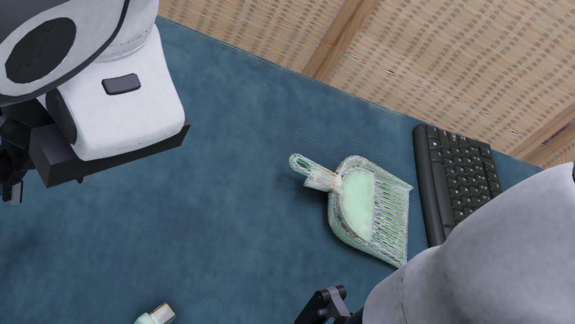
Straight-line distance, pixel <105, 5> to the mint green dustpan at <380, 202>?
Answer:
approx 566 millimeters
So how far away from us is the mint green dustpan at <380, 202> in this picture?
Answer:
733 millimeters or so.
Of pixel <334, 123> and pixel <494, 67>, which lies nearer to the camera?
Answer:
Pixel <334, 123>.
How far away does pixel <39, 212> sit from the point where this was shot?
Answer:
Its depth is about 538 millimeters.
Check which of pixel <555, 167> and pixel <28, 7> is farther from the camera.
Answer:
Pixel <555, 167> sits farther back.
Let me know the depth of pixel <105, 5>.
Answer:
The depth is 219 millimeters.
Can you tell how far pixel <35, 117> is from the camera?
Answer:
336 millimeters, roughly.
